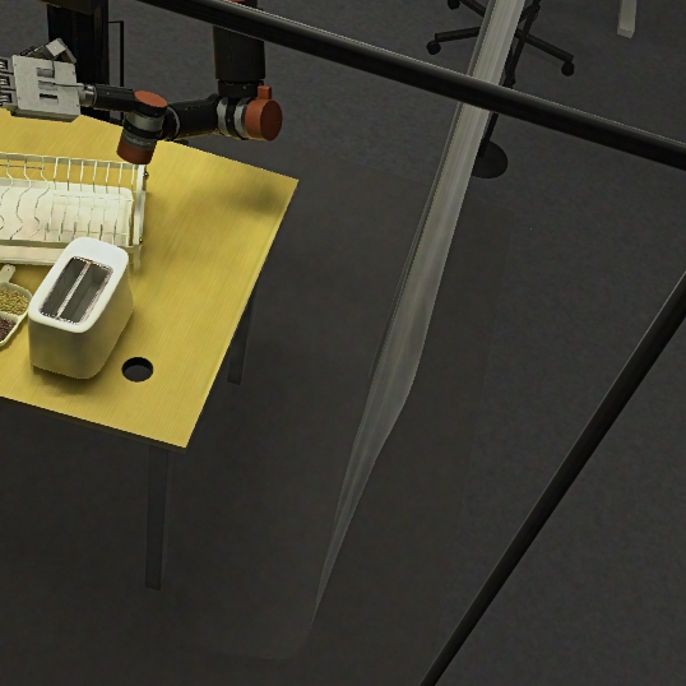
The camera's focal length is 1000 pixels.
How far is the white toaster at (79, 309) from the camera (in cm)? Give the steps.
Real span ≈ 27.1 cm
Opposite edges: (49, 370), (112, 244)
Apparent span = √((112 - 49)² + (370 - 244)²) = 141 px
Depth = focal length × real span / apparent span = 1000 × 27.1 / 141 = 192.2 cm
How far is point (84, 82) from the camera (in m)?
2.687
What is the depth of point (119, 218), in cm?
221.1
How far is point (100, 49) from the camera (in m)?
2.550
